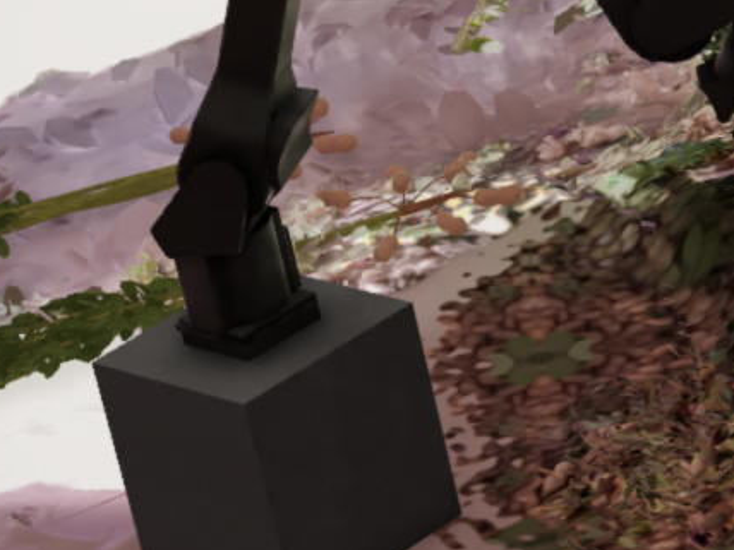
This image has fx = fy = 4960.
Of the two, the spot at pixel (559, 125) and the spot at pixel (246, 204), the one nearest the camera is the spot at pixel (246, 204).
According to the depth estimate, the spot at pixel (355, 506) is 2.97 m from the camera.
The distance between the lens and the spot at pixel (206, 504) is 2.97 m.
